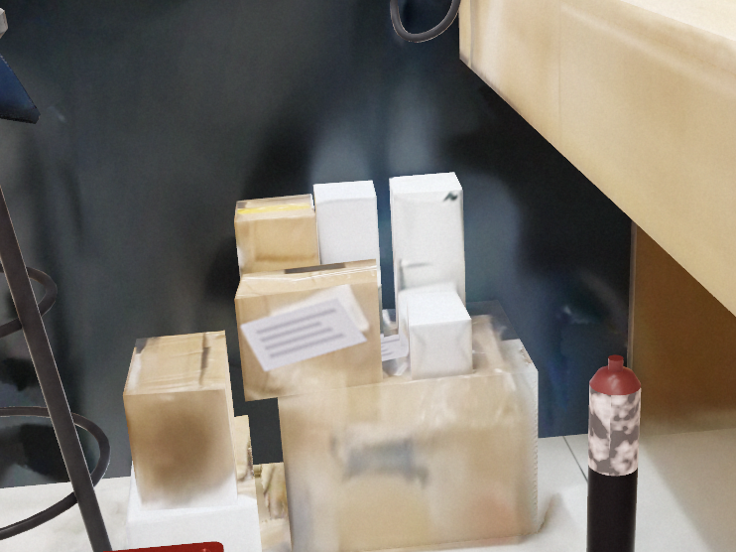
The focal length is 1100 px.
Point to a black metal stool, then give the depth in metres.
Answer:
[20,292], 1.292 metres

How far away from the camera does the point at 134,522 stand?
142.8cm

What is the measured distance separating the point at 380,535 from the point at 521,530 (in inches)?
7.79

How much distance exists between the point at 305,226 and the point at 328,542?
435 mm

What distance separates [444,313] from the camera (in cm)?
145.2

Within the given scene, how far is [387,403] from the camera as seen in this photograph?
4.744 ft

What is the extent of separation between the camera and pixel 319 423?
1.45 meters

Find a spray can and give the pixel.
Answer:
(612, 519)

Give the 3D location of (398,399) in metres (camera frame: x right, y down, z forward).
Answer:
(0.040, 0.163, 1.445)

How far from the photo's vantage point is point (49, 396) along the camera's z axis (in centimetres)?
133.6

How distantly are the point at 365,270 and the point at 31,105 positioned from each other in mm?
471

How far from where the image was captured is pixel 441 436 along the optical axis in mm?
1470

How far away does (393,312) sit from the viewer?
65.79 inches

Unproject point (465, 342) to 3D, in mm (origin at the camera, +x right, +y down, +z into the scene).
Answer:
(128, 86, 1437)

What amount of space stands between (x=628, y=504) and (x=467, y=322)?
30.4cm

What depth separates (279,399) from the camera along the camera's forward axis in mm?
1430

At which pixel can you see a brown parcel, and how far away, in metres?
(315, 322), 1.398 metres

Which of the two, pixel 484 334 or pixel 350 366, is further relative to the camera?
pixel 484 334

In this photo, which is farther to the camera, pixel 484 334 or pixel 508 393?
pixel 484 334
